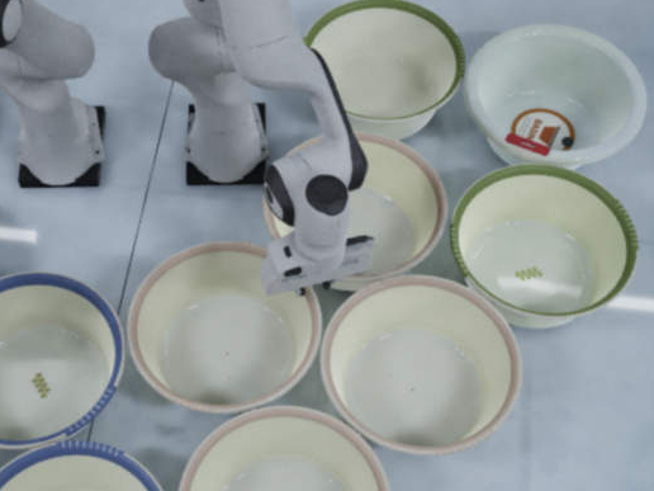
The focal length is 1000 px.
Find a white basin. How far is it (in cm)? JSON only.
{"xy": [511, 79], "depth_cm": 221.2}
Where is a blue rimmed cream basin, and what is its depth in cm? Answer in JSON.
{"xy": [12, 390], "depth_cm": 193.7}
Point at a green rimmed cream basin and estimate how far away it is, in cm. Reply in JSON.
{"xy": [535, 246], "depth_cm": 205.8}
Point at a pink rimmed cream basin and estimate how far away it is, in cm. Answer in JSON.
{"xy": [183, 333], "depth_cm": 198.7}
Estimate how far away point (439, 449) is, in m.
1.717
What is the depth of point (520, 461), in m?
1.845
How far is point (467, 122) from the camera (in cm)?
222.4
